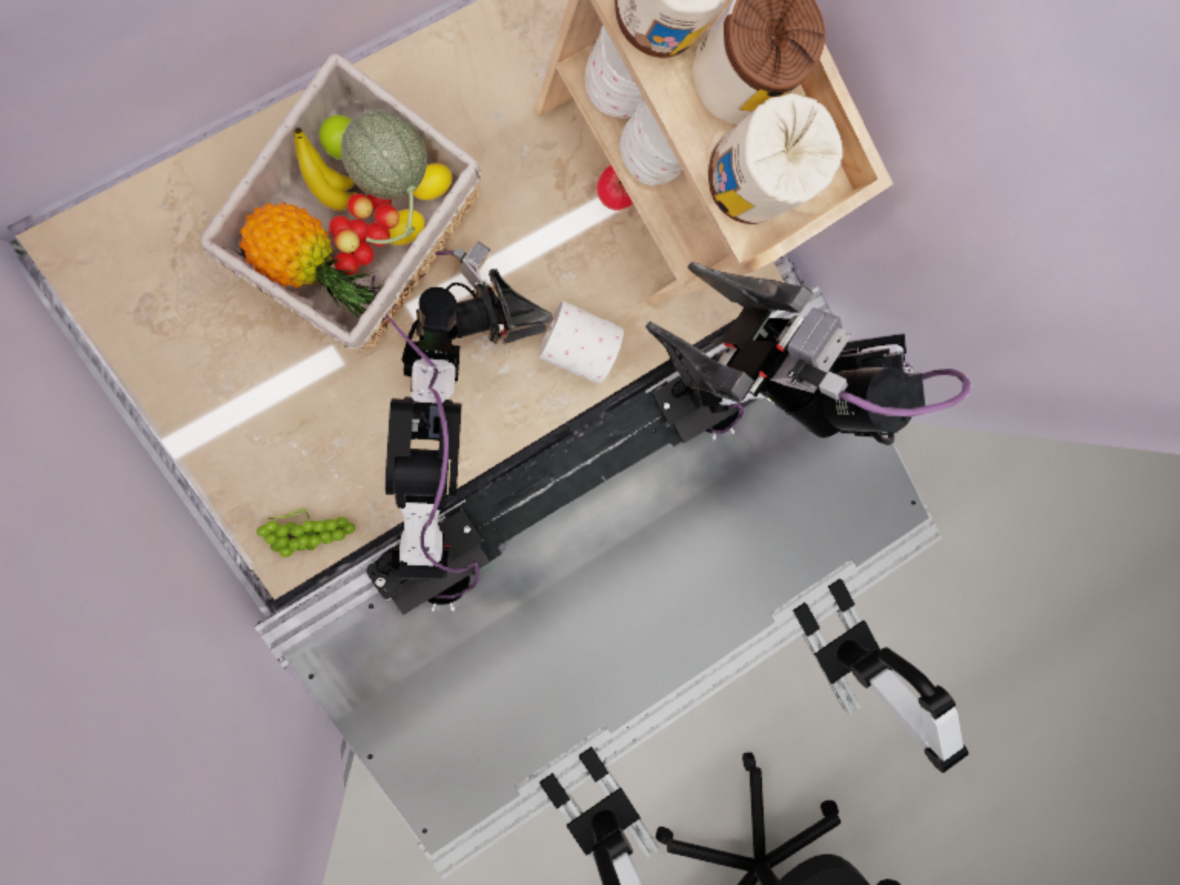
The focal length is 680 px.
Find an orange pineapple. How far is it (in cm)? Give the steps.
Position in the image: (281, 251)
Edges: (290, 285), (328, 232)
Apparent size = √((328 − 290)² + (285 − 232)²) = 65 px
Real size ≈ 10.1 cm
Depth = focal length × real size ÷ apparent size = 680 × 10.1 ÷ 65 = 105.7 cm
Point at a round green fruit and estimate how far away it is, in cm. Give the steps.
Position in the image: (389, 149)
Edges: (355, 183), (427, 162)
Apparent size = √((427 − 355)² + (183 − 162)²) = 75 px
Real size ≈ 11.0 cm
Depth = focal length × real size ÷ apparent size = 680 × 11.0 ÷ 75 = 99.7 cm
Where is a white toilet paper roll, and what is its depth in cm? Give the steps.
Position in the image: (581, 343)
Edges: (568, 371), (594, 315)
Apparent size = √((594 − 568)² + (371 − 315)²) = 62 px
Real size ≈ 10.6 cm
Depth = focal length × real size ÷ apparent size = 680 × 10.6 ÷ 62 = 116.3 cm
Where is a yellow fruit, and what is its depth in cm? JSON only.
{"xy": [309, 163], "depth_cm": 100.1}
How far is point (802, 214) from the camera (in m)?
0.86
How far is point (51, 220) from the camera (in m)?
1.07
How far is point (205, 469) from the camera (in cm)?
115.5
